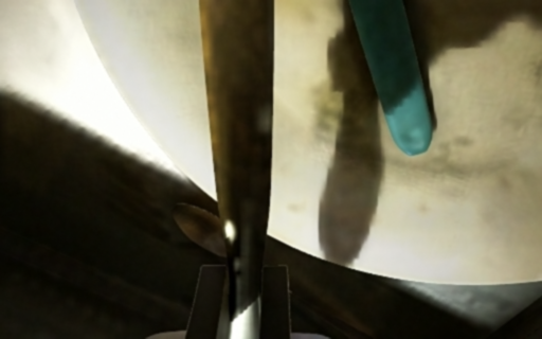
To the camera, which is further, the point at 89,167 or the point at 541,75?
the point at 89,167

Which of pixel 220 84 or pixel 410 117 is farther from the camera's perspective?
pixel 410 117

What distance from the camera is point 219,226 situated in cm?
24.4

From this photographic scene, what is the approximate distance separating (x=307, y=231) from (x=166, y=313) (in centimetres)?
12.2

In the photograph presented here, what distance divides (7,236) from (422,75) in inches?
9.08

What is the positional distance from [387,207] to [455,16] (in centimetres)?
7.9

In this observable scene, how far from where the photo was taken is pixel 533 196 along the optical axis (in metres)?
0.195

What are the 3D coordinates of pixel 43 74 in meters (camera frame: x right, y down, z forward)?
(-0.098, -0.041, 0.214)

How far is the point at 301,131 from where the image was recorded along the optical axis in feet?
0.647

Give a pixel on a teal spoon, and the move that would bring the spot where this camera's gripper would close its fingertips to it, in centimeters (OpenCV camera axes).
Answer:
(383, 16), offset (4.4, -8.6, 1.6)

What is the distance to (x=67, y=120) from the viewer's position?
0.738 feet

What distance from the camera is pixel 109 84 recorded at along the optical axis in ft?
0.697

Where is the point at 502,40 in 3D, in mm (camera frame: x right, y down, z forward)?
(79, -44, 168)

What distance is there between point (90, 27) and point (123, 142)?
0.069m

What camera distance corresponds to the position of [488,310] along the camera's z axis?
0.256 metres

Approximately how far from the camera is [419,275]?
0.212 meters

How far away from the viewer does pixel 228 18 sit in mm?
109

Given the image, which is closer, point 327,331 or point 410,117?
point 410,117

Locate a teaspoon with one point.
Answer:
(208, 228)
